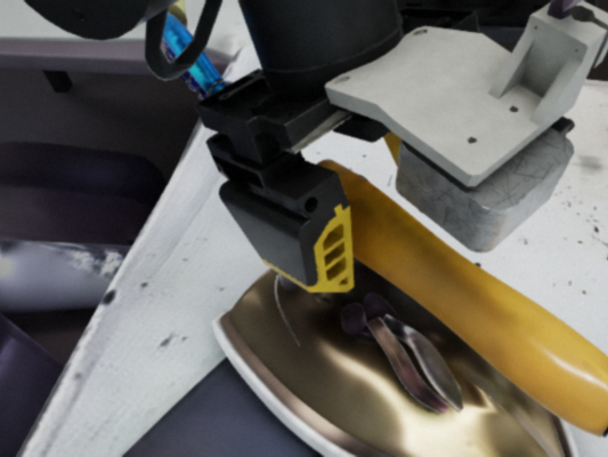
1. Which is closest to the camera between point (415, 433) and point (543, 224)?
point (415, 433)
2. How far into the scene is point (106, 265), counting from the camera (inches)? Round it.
44
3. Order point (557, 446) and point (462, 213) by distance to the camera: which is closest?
point (462, 213)
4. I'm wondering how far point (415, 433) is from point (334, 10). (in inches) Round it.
8
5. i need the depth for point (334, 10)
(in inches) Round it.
8
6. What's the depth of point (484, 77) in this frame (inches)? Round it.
8
